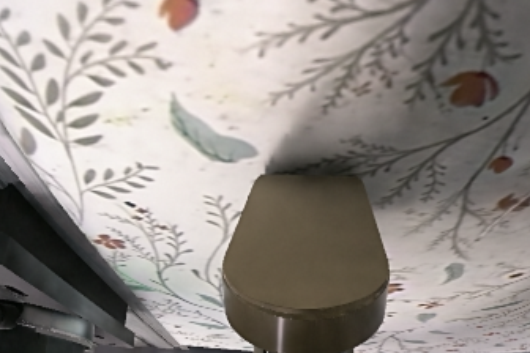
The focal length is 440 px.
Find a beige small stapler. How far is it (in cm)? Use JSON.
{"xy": [320, 256], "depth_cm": 7.1}
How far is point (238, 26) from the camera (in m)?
0.069
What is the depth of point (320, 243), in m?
0.075
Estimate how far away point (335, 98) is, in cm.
8.7
